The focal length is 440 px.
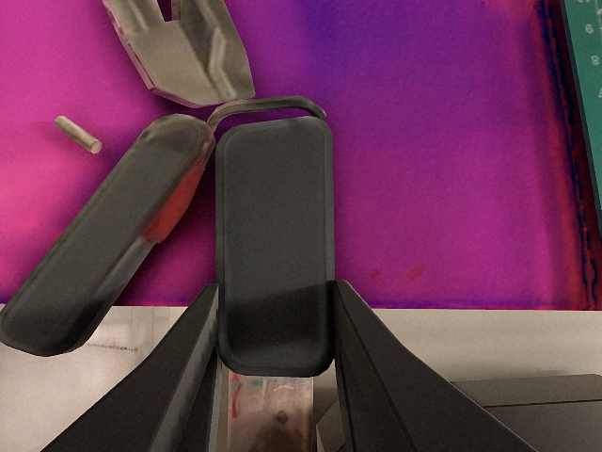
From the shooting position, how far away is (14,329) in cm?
10.3

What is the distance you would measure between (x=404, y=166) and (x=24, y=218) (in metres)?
0.11

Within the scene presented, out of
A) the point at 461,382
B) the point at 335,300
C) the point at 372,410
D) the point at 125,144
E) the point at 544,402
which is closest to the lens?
the point at 372,410

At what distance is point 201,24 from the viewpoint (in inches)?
4.93

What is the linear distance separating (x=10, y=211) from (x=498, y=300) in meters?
0.14

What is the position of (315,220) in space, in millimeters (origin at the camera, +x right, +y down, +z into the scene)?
(4, -1, 108)

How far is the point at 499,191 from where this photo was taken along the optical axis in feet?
0.42

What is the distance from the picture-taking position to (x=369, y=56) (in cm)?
13.2

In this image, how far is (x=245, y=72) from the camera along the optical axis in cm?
12.2

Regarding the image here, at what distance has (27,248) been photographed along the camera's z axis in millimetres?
120

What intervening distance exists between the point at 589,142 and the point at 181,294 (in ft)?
0.40

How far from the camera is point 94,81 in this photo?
0.13m

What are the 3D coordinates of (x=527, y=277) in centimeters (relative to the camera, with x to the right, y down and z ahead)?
(6.4, 1.5, 12.5)

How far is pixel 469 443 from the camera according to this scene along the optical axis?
0.05 meters

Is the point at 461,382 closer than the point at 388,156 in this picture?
No

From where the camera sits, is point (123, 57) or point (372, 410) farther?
point (123, 57)

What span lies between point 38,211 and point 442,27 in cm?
13.0
